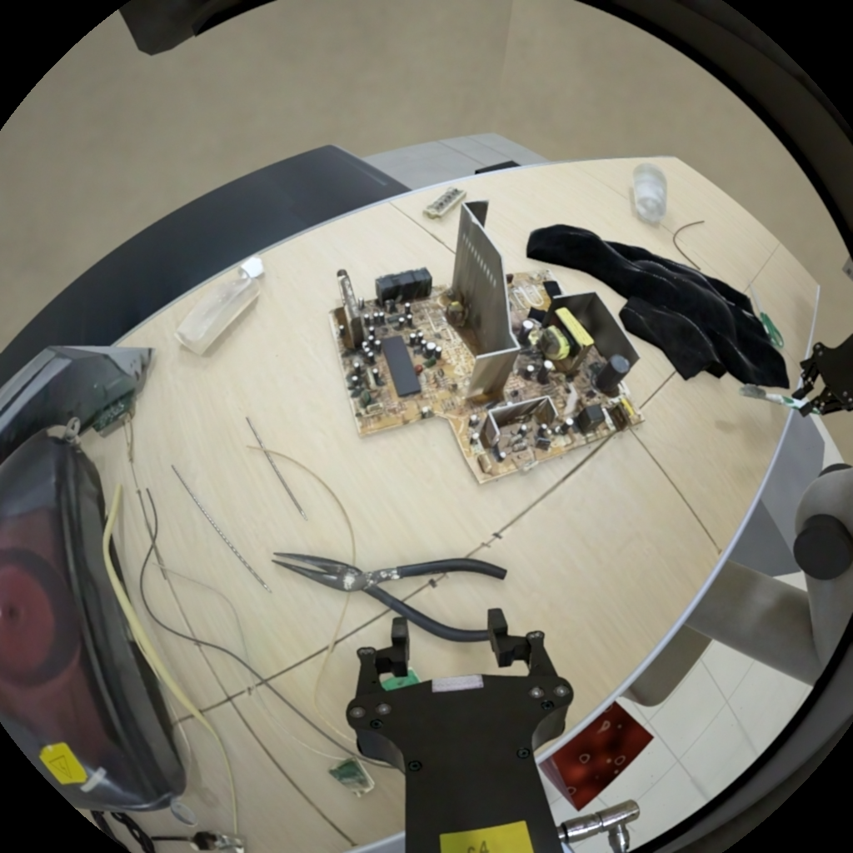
1. how far sideways is the brown circuit board near (509, 411) from the tool tip
57 mm to the right
2. How far must the arm move sideways so the gripper is aligned with the needle nose pliers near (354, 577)?
61 mm to the left
3. Should the hand be moved left or right to match up with the spot at (197, 336)?
Left
4. how do i move the hand so it points straight at the spot at (41, 391), left/right and up/down
359 mm to the left, 140 mm up
5. How far must the arm move sideways so the gripper is aligned with the spot at (389, 606)?
36 mm to the left
6. What's the camera's distance to the whitish rectangular strip near (439, 214)?
406 mm
7. How far is it, along the gripper's heading, from the fingertips to the needle nose pliers?
60 mm
